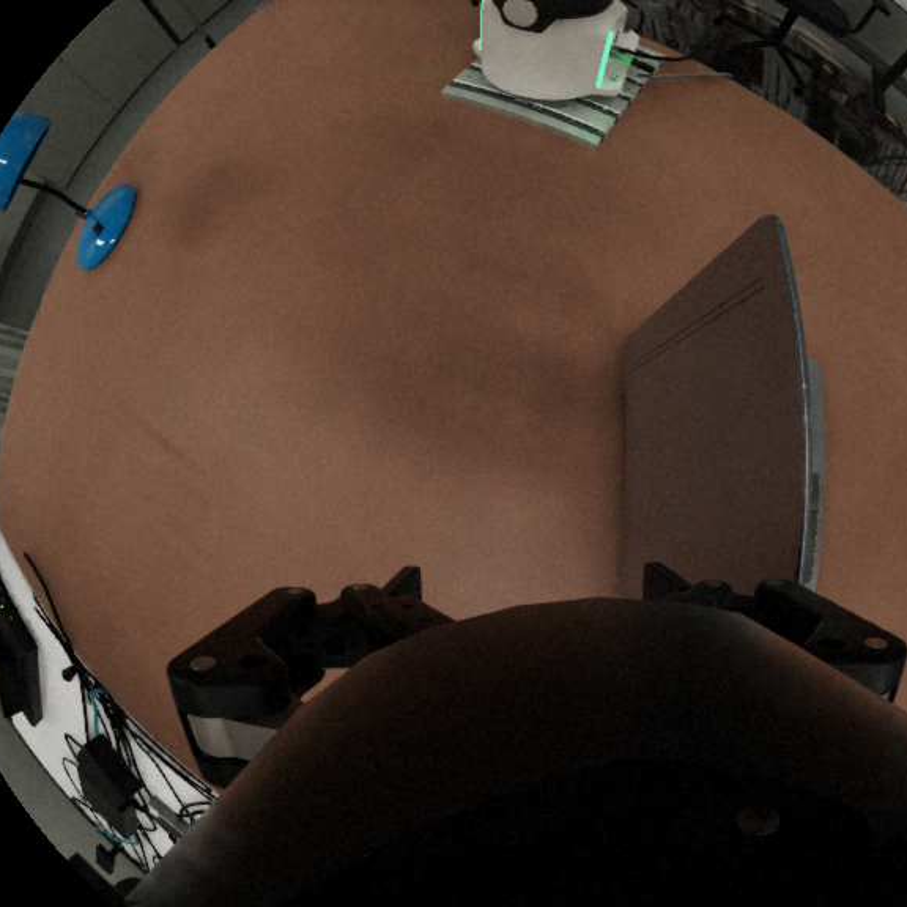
To line up with the surface at [443, 520], the gripper must shift left.
The jaws are nearer to one of the surface at [643, 462] and the surface at [262, 432], namely the surface at [643, 462].
